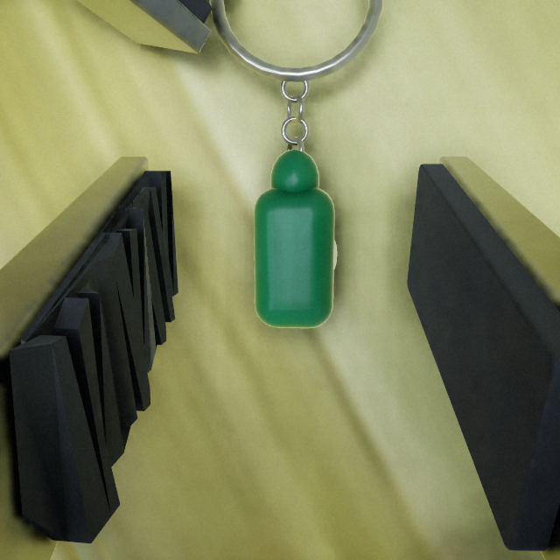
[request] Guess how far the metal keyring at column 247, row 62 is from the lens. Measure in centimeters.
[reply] 9 centimeters
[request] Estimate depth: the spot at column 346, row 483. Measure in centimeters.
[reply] 11 centimeters
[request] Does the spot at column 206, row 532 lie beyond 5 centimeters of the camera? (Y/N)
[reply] Y
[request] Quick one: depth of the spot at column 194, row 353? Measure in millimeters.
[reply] 107 millimeters
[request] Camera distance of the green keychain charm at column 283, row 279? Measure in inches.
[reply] 4 inches
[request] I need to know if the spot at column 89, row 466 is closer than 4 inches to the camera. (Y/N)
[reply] Y
